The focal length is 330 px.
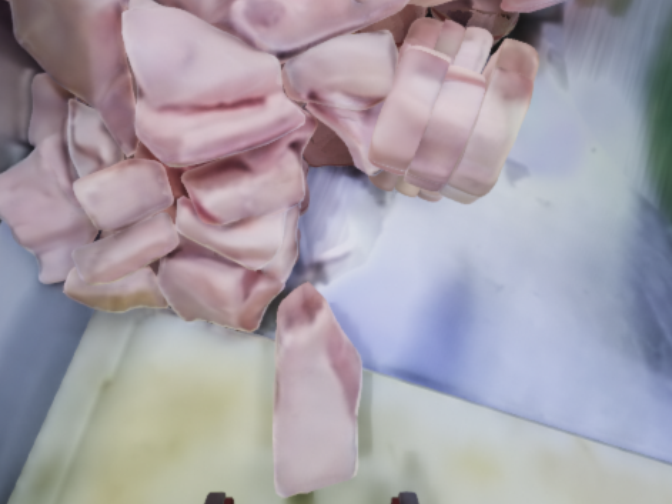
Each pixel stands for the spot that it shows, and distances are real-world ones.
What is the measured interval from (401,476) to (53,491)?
167 millimetres

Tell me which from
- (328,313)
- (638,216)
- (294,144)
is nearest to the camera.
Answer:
(328,313)

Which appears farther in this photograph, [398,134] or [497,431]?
[497,431]

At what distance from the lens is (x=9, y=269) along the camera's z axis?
18.8 cm

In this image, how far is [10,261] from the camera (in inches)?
7.44

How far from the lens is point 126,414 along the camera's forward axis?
163 mm

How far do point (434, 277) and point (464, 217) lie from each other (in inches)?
1.58

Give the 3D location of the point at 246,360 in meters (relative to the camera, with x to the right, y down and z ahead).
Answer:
(-0.046, 0.055, 0.168)

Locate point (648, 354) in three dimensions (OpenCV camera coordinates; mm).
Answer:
(168, 55, 181)

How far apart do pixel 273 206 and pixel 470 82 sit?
0.324ft

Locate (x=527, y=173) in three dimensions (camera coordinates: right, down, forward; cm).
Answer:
(11.4, -4.7, 20.0)

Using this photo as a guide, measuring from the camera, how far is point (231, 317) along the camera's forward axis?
0.520 ft

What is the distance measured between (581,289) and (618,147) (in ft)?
0.301

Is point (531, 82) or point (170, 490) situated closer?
point (531, 82)

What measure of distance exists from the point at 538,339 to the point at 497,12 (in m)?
0.189

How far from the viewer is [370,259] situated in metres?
0.190

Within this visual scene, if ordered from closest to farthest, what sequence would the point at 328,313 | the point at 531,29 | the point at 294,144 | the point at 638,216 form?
the point at 328,313, the point at 294,144, the point at 638,216, the point at 531,29

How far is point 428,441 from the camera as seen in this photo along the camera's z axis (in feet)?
0.529

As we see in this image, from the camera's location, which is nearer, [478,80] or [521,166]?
[478,80]

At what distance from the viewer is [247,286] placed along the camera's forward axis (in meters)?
0.153

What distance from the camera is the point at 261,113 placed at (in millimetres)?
118

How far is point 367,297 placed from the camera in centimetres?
18.6

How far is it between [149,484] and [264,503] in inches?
2.21
